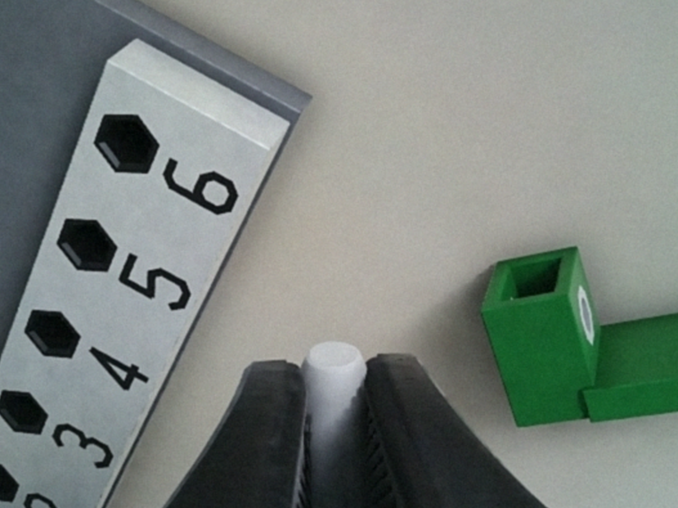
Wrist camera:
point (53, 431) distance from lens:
238 mm
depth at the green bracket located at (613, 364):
200 mm
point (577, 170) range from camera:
202 mm
